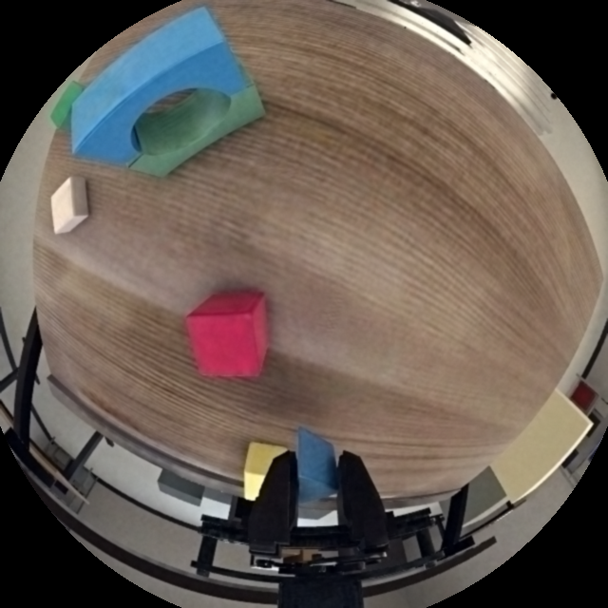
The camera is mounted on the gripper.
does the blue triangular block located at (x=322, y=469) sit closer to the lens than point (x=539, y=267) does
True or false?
true
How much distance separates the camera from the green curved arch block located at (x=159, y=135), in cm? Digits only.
6.7
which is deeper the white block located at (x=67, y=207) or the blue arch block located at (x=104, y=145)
white block
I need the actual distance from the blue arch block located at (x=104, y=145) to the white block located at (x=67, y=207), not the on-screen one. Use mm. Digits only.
86
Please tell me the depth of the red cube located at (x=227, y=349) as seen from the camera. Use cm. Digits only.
8.8
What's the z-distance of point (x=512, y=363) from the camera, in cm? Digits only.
13.4
